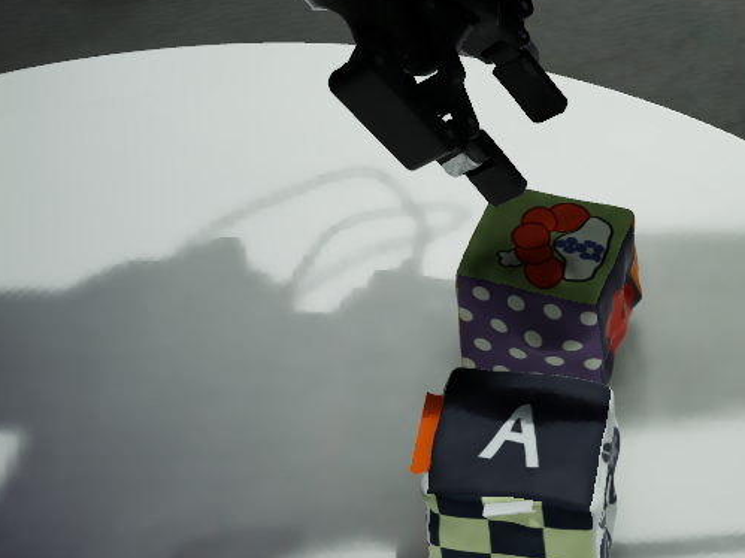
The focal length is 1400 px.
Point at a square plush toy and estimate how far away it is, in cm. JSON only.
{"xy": [499, 430], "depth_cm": 61.9}
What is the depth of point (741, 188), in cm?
87.3
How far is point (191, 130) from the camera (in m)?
0.928
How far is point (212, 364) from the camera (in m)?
0.766
